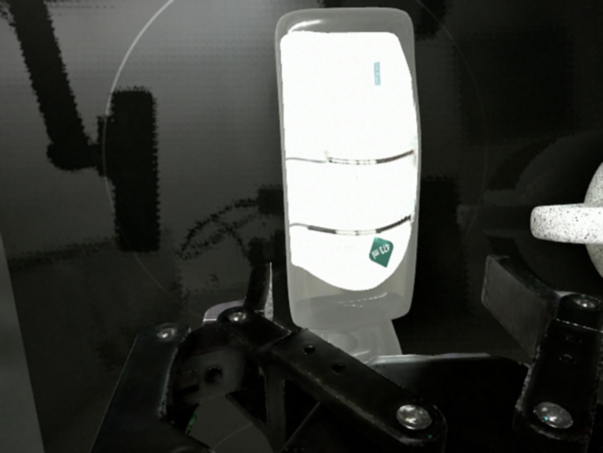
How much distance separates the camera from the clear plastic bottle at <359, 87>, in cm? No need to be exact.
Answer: 19
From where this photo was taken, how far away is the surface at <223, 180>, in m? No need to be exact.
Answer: 0.24
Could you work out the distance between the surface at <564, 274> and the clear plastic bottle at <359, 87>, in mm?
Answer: 178
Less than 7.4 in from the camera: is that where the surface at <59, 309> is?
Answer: no
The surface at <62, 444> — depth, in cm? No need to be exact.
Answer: 25
